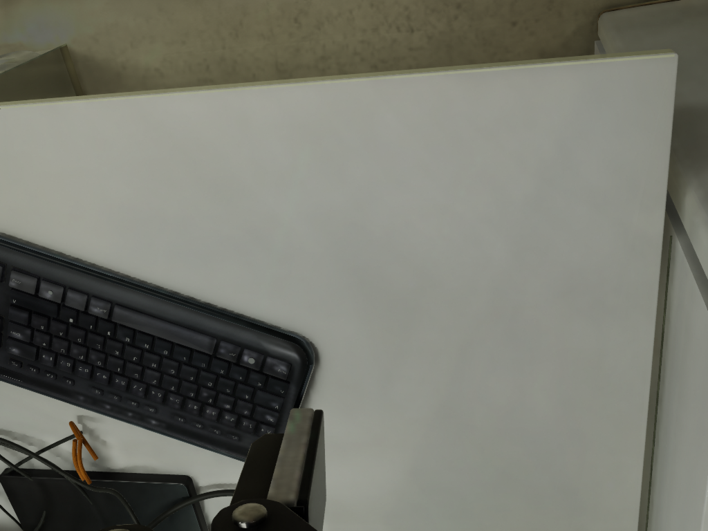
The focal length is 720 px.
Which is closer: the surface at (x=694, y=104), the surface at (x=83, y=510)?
surface at (x=694, y=104)

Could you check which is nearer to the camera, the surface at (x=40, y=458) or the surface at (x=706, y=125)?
surface at (x=706, y=125)

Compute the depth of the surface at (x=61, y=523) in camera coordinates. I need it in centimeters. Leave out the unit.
86.9

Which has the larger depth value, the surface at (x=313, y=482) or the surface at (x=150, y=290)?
surface at (x=150, y=290)

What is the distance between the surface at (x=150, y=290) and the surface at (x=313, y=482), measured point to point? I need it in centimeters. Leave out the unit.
58.1

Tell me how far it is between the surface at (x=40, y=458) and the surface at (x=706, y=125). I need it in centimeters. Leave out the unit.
76.7

